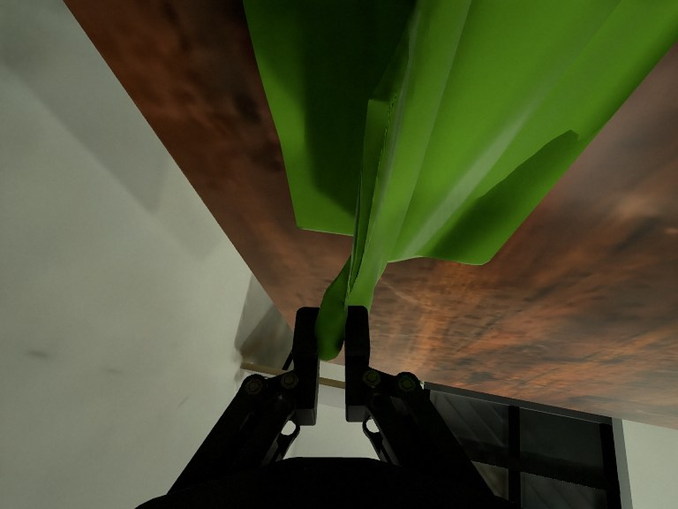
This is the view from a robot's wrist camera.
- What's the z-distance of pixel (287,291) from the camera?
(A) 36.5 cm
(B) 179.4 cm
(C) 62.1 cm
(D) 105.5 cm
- (A)
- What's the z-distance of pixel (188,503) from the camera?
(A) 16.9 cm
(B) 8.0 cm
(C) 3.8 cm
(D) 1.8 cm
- (B)
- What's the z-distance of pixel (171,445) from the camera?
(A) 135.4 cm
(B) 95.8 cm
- (B)
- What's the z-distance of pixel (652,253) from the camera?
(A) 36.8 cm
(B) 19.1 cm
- (B)
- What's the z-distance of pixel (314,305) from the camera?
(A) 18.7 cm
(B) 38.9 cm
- (B)
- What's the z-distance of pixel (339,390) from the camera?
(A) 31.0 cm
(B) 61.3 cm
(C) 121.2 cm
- (C)
